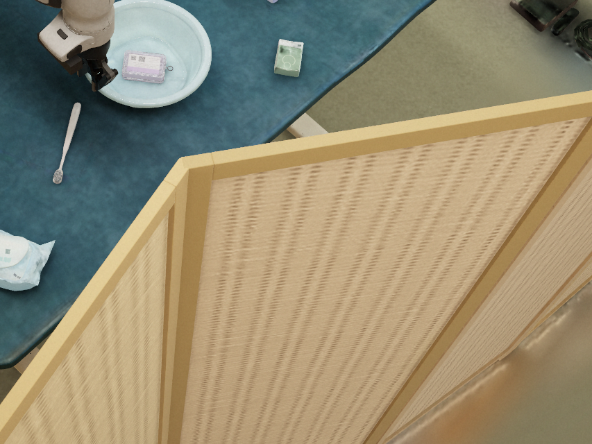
Tell me the distance from the viewpoint to the spot at pixel [109, 396].
(1) 66 cm
(2) 141 cm
Answer: 2
Depth difference? the spot at pixel [92, 265] vs. the spot at pixel [404, 125].
(1) 135 cm
(2) 90 cm
(3) 202 cm
(4) 60 cm
Answer: 2
Say how much deeper the toothbrush at [77, 107] sits than the spot at pixel [235, 219].
(1) 64 cm
(2) 94 cm
Answer: 2
Determine whether the spot at pixel [522, 309] is positioned at a distance of less than 500 cm from the camera.
(1) No
(2) Yes
Answer: 2
